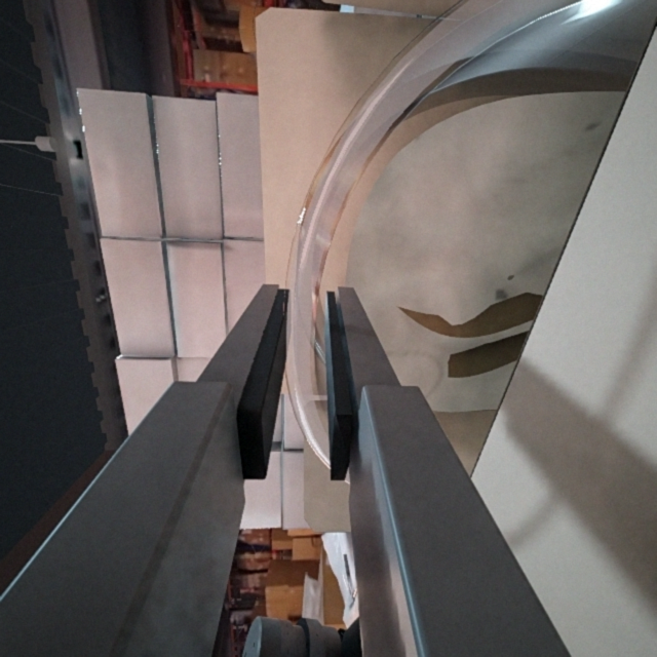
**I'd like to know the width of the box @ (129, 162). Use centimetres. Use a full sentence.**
The breadth of the box @ (129, 162) is about 6.8 cm.

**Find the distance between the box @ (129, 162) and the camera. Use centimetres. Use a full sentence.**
The camera is separated from the box @ (129, 162) by 31.9 cm.

